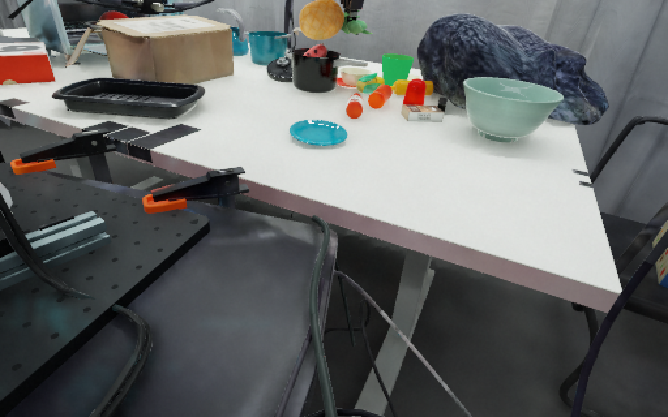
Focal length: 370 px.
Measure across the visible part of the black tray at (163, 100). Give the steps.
True span ≈ 24.6 cm
Edges: (55, 92), (196, 103)
Apparent span = sqrt((196 - 55)^2 + (103 - 92)^2) = 141 px
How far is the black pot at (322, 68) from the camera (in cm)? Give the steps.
True span ≈ 8.3 cm
Edges: (326, 54), (326, 92)
Apparent span = 92 - 54 = 38 px
Distance from the camera = focal length * true span / apparent span = 370 * 8.3 / 38 = 80.8 cm
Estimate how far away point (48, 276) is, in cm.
27.8
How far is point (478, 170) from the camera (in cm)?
56.7
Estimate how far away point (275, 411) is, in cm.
23.1
